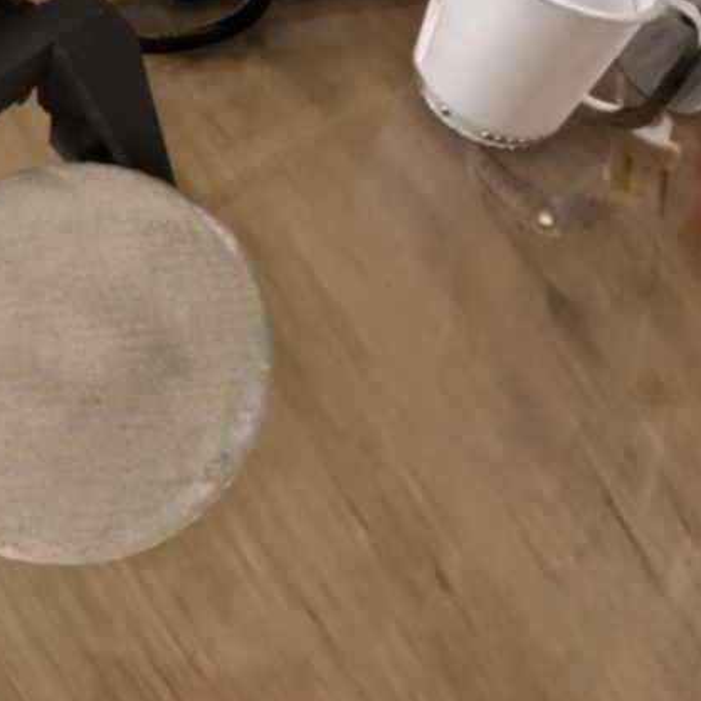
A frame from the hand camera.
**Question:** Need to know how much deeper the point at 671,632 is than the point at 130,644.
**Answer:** About 4 centimetres

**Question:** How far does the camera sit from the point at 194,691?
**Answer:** About 21 centimetres

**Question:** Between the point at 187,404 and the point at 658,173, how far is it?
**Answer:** About 28 centimetres

